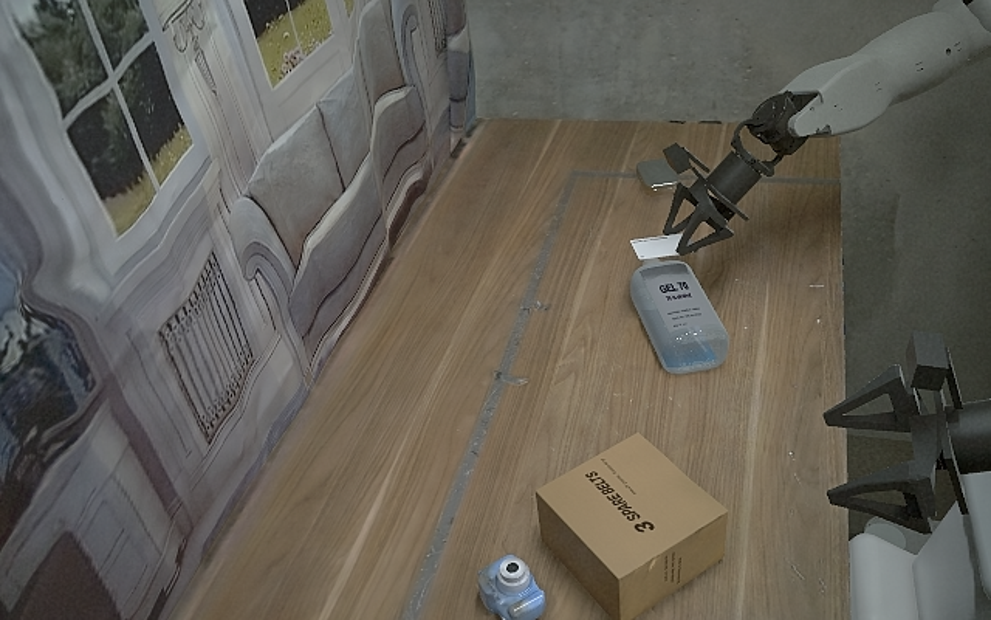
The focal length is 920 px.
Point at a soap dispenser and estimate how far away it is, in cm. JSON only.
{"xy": [682, 343], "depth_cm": 124.5}
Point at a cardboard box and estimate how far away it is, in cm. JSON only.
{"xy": [638, 526], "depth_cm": 98.2}
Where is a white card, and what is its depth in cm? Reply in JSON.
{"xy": [641, 248], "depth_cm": 133.8}
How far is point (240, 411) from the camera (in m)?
1.157
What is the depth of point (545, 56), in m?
1.896
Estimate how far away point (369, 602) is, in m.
1.050
